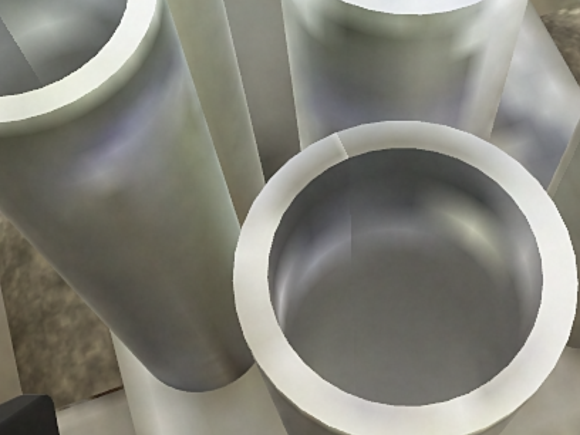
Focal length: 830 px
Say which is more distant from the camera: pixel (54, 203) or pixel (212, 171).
pixel (212, 171)
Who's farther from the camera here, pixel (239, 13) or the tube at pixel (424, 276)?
pixel (239, 13)
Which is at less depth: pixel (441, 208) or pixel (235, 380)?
pixel (441, 208)
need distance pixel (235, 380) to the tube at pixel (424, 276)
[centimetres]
12.9
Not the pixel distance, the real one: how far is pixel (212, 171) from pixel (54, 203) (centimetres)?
3.9
